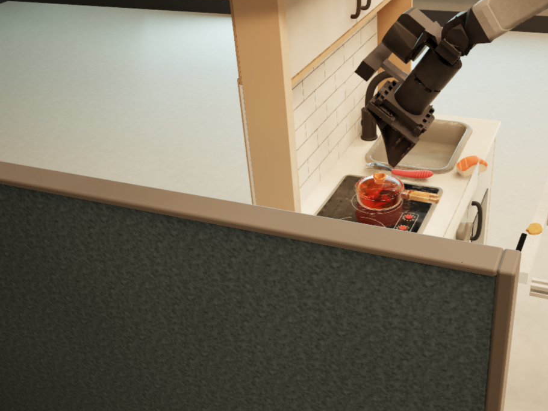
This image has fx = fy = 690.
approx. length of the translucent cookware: 8 cm.
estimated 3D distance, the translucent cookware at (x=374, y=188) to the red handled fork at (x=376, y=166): 14 cm.
